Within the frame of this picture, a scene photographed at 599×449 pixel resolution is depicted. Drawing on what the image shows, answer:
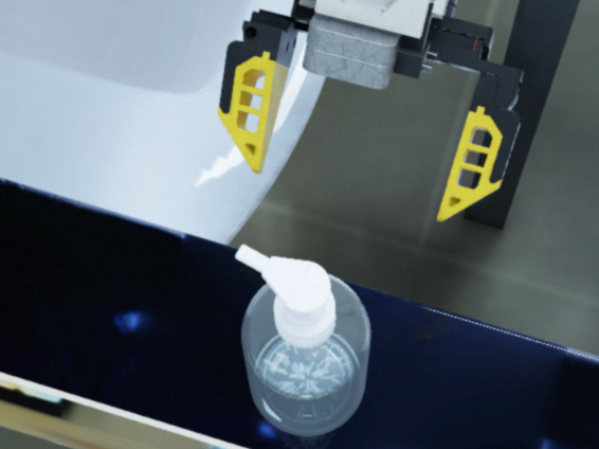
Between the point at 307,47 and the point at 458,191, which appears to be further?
the point at 458,191

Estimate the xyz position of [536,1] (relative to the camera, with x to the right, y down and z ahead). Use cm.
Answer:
(17.3, -16.3, 141.5)

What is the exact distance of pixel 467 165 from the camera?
0.964m

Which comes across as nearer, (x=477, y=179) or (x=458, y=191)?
(x=458, y=191)

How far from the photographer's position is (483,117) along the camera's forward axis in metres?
0.953

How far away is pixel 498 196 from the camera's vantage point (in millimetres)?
1878

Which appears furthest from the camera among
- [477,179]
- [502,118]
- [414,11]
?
[477,179]

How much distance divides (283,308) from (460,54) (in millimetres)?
153

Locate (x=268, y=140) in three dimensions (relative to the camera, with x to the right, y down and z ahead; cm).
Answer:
(-1.6, -4.3, 100.0)

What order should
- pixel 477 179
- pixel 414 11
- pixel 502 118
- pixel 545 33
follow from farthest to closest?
1. pixel 477 179
2. pixel 545 33
3. pixel 502 118
4. pixel 414 11

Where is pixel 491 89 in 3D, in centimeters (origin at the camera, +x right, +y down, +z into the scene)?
(9.4, -6.6, 94.7)

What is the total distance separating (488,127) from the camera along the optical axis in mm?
954

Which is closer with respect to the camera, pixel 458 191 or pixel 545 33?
pixel 458 191

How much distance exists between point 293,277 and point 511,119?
145 millimetres

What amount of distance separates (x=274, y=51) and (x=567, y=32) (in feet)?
1.755

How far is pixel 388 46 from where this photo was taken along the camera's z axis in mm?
889

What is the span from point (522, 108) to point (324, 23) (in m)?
0.755

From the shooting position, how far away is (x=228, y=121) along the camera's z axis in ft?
3.216

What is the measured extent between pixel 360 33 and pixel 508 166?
90.6cm

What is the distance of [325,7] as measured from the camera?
35.35 inches

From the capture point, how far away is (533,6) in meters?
1.426

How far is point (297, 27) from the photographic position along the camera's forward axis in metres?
1.002

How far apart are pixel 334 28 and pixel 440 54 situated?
7.6cm
